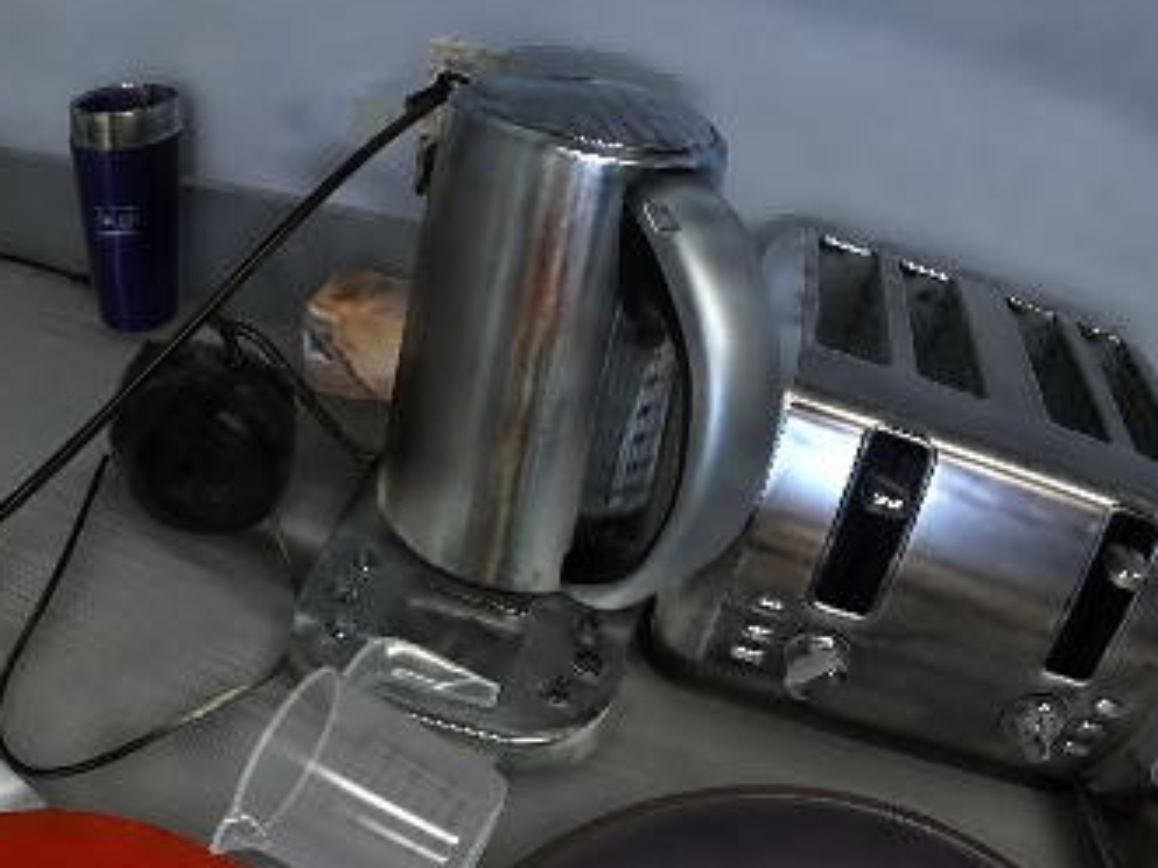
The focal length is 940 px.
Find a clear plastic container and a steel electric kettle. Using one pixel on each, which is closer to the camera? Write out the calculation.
Clear plastic container: pixel (404, 852), depth ≈ 32.0 cm
Steel electric kettle: pixel (561, 414), depth ≈ 41.0 cm
Depths: 32.0 < 41.0
Answer: clear plastic container
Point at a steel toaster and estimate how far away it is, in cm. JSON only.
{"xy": [925, 516], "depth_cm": 37.6}
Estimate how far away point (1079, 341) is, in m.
0.467
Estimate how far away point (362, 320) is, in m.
0.598
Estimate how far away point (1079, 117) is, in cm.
46.4
